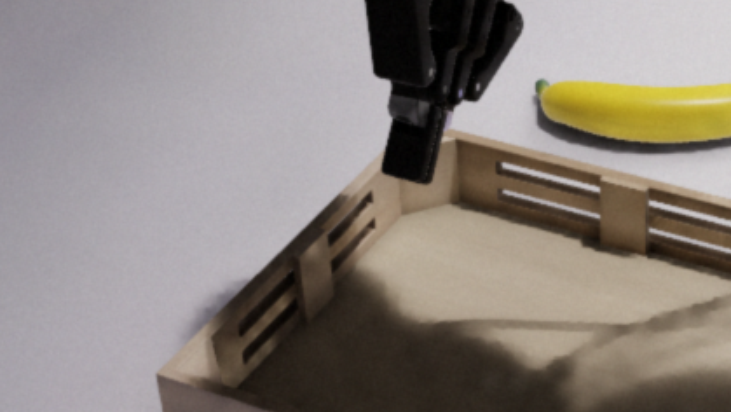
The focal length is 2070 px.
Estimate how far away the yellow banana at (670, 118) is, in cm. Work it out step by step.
Actual size ≈ 3.6 cm
Edge pixels: (670, 87), (670, 142)
Size in the image = 142 - 87 = 55 px
Distance from the camera = focal length × actual size / size in the image = 2070 × 3.6 / 55 = 135.5 cm
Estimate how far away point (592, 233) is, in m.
1.28
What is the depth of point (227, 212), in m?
1.34
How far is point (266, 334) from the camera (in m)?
1.20
